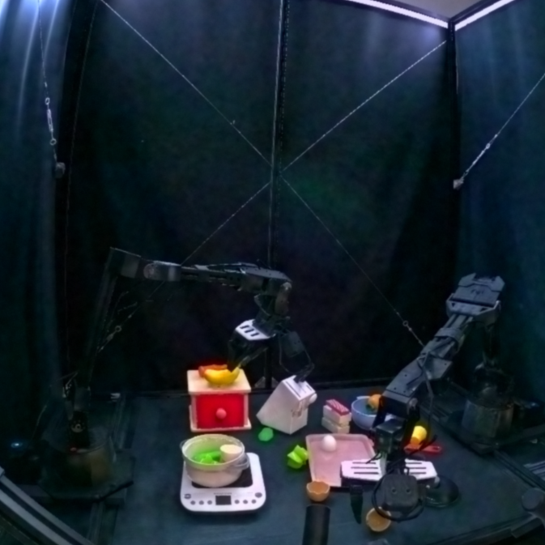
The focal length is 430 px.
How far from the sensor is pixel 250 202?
1.183 metres

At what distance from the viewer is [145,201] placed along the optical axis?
43.94 inches

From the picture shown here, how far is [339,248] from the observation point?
1.258 metres

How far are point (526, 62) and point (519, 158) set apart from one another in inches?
11.26

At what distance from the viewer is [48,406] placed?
92.8 cm

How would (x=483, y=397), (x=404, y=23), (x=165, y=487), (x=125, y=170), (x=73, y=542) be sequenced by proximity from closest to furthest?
(x=73, y=542) < (x=165, y=487) < (x=483, y=397) < (x=125, y=170) < (x=404, y=23)

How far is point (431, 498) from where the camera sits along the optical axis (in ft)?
2.224

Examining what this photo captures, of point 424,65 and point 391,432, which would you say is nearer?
point 391,432

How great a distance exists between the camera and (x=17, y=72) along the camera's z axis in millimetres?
686

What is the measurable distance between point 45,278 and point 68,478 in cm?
50.6

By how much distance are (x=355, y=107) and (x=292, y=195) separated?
34.3 cm

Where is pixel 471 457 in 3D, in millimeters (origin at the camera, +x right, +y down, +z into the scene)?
(459, 421, 840)

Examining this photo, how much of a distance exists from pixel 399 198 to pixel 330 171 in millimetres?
243

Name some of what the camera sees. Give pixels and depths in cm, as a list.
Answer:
- white round container [221, 472]: 68.4 cm
- wooden box [225, 411]: 97.8 cm
- white toy stove [210, 499]: 65.9 cm
- white knife block [278, 410]: 98.3 cm

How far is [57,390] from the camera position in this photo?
3.367ft

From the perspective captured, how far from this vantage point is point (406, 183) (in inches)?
50.60

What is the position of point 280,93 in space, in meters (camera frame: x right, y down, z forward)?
(0.019, -0.511, 1.145)

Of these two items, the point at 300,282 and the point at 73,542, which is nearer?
the point at 73,542
